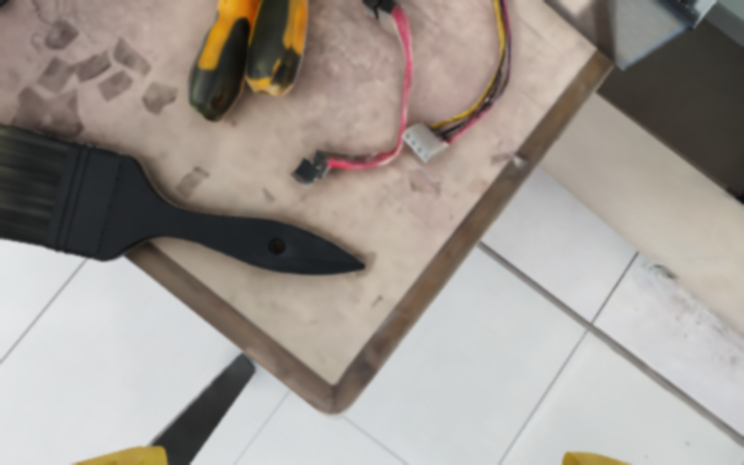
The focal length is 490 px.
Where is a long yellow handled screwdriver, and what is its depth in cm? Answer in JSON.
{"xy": [284, 50], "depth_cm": 26.4}
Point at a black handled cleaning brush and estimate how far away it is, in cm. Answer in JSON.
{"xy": [42, 199], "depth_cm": 27.2}
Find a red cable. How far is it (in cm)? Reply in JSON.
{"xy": [398, 25], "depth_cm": 27.0}
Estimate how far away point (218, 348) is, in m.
0.885
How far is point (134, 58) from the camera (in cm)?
29.0
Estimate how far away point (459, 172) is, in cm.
29.9
